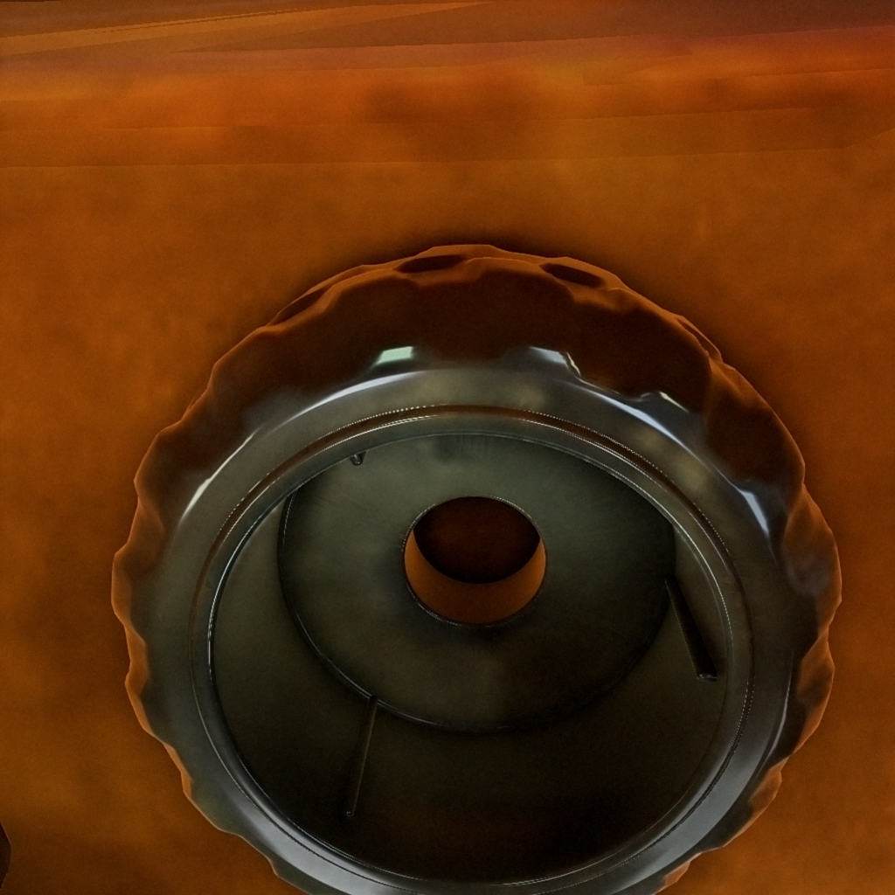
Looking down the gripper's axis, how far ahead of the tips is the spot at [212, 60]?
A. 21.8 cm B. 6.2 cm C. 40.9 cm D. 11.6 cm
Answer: B
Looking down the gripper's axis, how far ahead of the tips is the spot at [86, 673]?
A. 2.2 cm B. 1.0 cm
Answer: A
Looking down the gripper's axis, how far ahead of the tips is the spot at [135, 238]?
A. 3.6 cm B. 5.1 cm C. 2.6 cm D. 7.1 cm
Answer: A
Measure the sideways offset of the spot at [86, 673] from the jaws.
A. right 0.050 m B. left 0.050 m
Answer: B
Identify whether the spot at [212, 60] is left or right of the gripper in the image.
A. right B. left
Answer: B
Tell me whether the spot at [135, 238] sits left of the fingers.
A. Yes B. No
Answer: A
